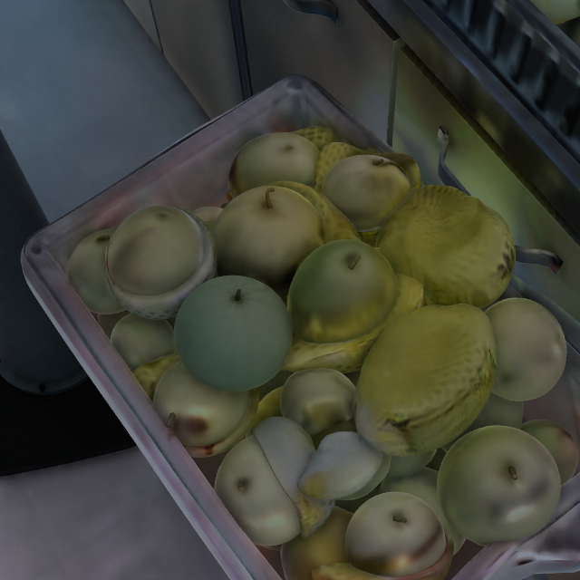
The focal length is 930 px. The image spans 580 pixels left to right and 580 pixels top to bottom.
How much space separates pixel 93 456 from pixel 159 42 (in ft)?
2.826

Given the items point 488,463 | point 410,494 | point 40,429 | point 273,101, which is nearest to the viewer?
point 488,463

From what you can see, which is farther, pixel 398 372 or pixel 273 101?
pixel 273 101

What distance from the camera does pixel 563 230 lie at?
0.837m

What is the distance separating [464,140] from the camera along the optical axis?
36.16 inches

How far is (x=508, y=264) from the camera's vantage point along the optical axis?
790 mm

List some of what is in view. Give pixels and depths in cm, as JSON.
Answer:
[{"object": "pale green melon", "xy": [218, 317], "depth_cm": 76.5}]

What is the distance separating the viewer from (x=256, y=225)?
2.724ft

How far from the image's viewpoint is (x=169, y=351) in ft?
2.804

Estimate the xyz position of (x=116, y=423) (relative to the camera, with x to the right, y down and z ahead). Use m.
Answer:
(-0.290, 0.223, 1.549)

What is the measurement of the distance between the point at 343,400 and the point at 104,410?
86.3 cm

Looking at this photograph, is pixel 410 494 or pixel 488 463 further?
pixel 410 494

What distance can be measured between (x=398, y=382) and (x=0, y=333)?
0.842 meters

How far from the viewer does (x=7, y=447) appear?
153.9 cm

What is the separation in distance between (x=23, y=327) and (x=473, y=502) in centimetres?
86.3

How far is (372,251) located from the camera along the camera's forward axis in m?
0.800

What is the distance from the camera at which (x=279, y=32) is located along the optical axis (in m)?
1.234

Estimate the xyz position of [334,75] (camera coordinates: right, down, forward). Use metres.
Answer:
(0.055, -0.263, 1.137)
